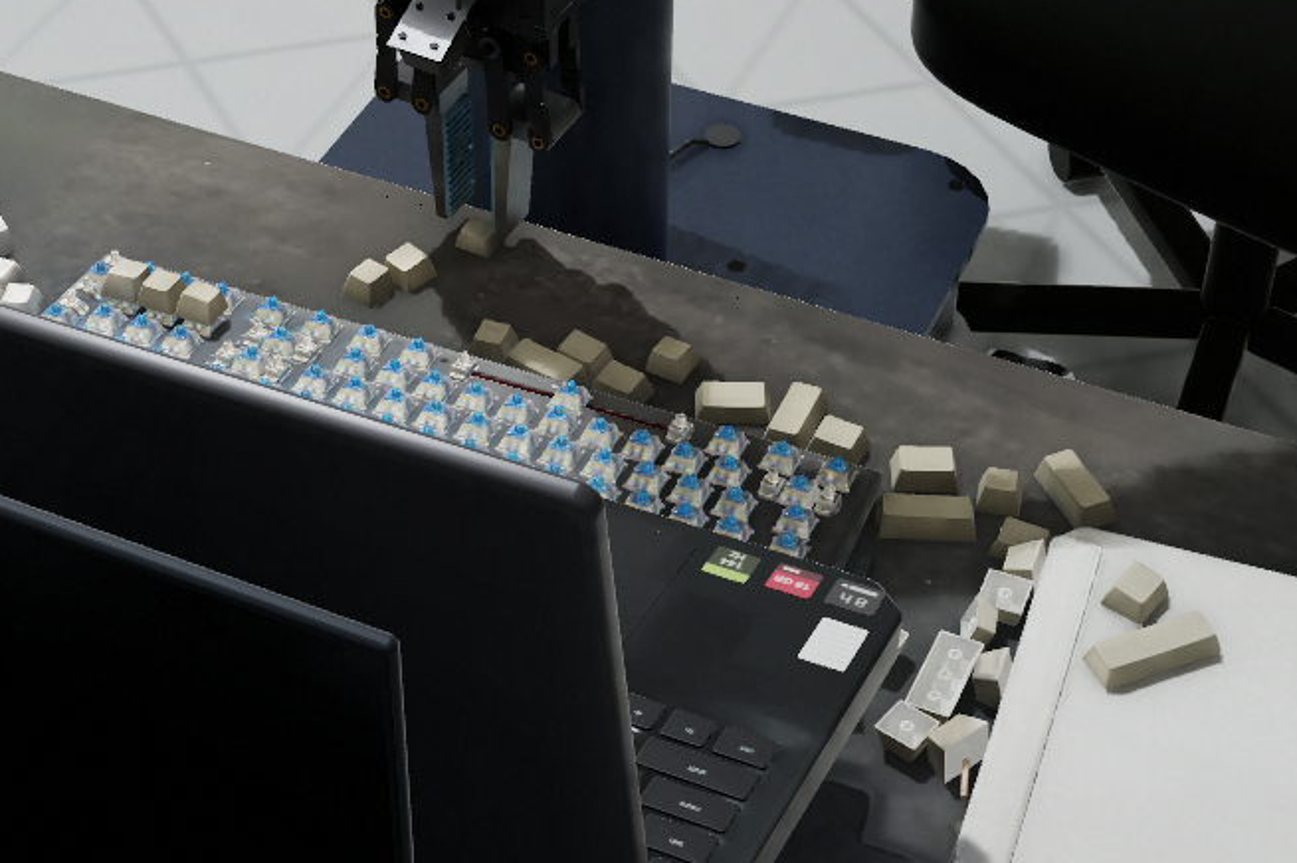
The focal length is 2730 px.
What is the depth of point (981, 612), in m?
1.089
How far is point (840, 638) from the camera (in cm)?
95.5
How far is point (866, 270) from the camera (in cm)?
194.3
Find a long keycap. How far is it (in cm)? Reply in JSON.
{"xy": [1072, 487], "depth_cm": 114.8}
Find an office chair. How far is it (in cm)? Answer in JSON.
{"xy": [1212, 24], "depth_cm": 187.1}
